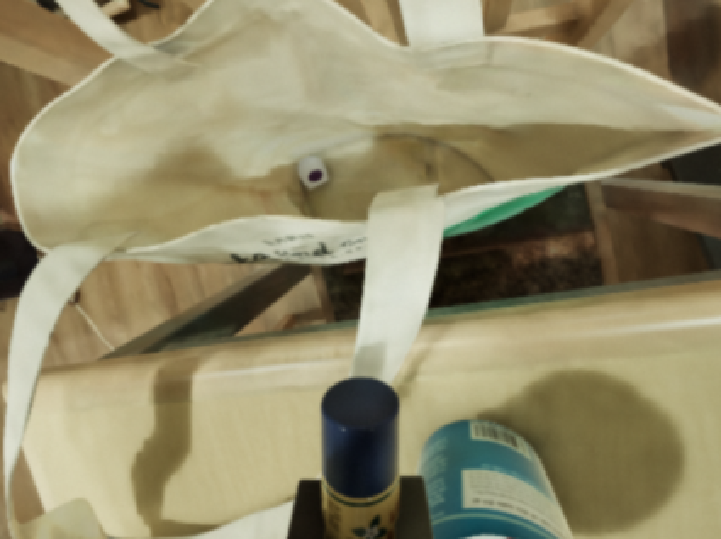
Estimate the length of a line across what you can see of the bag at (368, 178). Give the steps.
True size ≈ 35.0 cm
Edges: (15, 205), (673, 156)
Size in the image = √((673 − 15)² + (205 − 156)²) = 660 px
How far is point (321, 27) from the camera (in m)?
0.206
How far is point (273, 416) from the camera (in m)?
0.238
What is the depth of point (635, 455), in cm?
19.4
